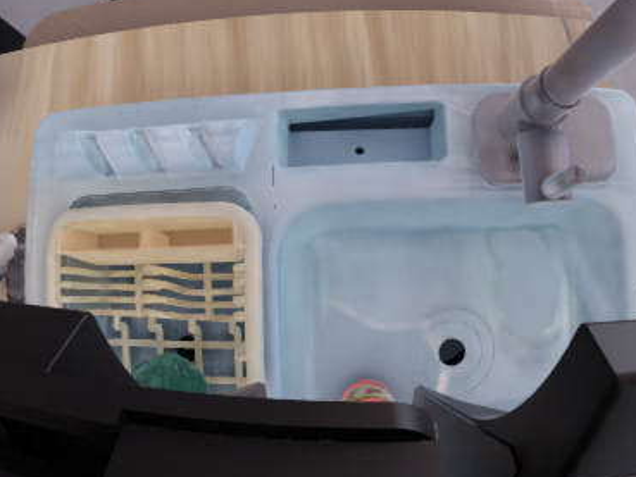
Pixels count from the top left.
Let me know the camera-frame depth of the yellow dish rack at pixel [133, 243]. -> The camera is separated from the yellow dish rack at pixel [133, 243] by 300 mm.
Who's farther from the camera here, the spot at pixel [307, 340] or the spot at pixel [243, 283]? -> Of the spot at pixel [307, 340] and the spot at pixel [243, 283], the one farther from the camera is the spot at pixel [307, 340].
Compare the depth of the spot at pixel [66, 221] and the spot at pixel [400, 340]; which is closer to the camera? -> Comparing the spot at pixel [66, 221] and the spot at pixel [400, 340], the smaller distance from the camera belongs to the spot at pixel [66, 221].
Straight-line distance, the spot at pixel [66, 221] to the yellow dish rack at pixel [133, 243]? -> The straight-line distance between the spot at pixel [66, 221] and the yellow dish rack at pixel [133, 243] is 51 mm.
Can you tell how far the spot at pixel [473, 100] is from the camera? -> Relative to the camera, the spot at pixel [473, 100] sits at a depth of 261 mm.
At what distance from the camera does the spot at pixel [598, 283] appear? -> Seen from the camera, the spot at pixel [598, 283] lies at a depth of 274 mm.
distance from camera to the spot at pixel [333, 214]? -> The depth of the spot at pixel [333, 214] is 279 mm.
